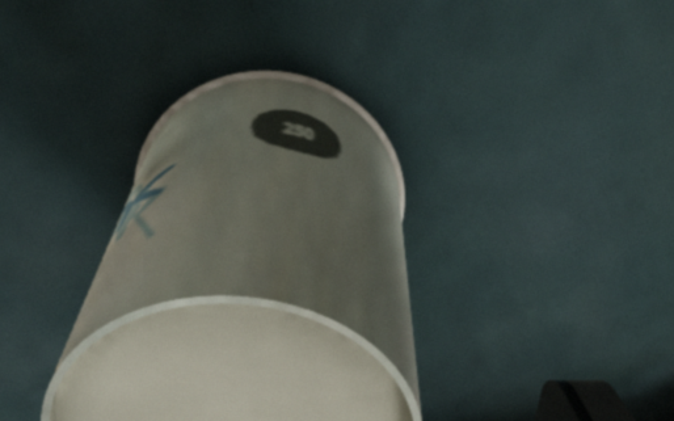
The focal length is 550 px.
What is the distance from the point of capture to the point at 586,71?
13.6 cm

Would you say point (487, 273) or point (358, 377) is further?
point (487, 273)

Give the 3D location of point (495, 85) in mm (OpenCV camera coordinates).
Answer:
(39, -31, 137)

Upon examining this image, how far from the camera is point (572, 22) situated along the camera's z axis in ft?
0.431

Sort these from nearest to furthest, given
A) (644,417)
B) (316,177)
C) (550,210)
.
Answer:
(316,177) → (550,210) → (644,417)

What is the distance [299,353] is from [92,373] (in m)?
0.028

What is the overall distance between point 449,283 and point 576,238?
38mm

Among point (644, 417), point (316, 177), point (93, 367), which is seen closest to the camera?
point (93, 367)

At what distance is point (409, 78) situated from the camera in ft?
0.442

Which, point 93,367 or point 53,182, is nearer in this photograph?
point 93,367

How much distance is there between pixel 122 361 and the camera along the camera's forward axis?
0.234ft

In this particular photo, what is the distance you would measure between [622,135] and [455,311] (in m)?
0.066

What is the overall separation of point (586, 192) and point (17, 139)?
0.492 ft

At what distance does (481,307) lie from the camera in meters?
0.165

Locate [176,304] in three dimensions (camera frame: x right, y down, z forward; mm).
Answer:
(-19, 11, 63)

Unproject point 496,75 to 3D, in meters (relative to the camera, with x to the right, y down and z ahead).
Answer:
(0.039, -0.033, 0.136)

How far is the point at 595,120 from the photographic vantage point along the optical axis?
14.2 centimetres

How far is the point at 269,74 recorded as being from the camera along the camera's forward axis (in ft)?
0.427

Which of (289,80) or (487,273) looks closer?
(289,80)

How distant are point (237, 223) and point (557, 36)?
97 mm

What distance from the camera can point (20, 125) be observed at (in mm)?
135

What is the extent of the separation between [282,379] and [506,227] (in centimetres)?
9.9

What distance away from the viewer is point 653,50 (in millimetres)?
135
